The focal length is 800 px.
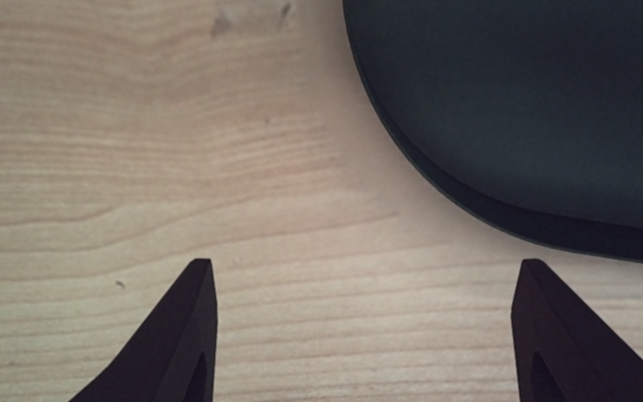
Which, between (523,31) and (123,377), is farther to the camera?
(523,31)

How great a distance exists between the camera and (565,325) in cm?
10.8

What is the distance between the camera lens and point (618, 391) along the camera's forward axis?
0.09 m

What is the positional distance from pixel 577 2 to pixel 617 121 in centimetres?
3.7

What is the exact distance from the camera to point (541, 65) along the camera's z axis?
0.23m

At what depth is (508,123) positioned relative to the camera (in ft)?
0.78

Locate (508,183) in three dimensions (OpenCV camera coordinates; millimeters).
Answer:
(57, -5, 242)

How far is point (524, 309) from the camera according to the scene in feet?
0.42

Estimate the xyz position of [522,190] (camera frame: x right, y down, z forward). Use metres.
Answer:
(0.061, -0.003, 0.243)

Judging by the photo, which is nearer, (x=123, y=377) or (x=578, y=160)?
(x=123, y=377)

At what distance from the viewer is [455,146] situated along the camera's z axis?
0.24m

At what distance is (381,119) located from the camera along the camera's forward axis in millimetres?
208

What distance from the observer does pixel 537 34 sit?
0.752 ft

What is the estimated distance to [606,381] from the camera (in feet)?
0.31

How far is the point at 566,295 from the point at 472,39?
0.13 metres

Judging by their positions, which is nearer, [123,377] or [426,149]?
[123,377]

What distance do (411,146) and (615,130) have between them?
62mm

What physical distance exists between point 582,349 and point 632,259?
0.419 ft

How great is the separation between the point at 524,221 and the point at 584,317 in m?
0.12

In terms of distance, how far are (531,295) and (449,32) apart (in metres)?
0.12

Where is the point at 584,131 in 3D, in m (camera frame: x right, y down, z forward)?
(0.078, -0.021, 0.237)
